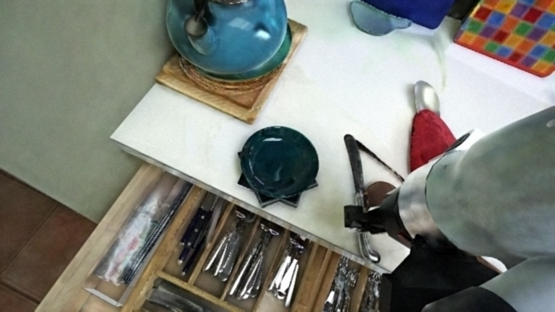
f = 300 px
Farther one, the spoon at pixel 239,213 or the blue kettle at pixel 233,32?
the spoon

i need the depth for the dark green plate at pixel 288,172
In inches, please. Round it. Write numbers in words.
twenty inches

How much distance separates the camera from the wooden board at pixel 269,87, in inches? Round it. Write numbers in words.
twenty-three inches

Hey, how wide's the dark green plate at pixel 288,172, in inches? Round it. Write numbers in words.
five inches

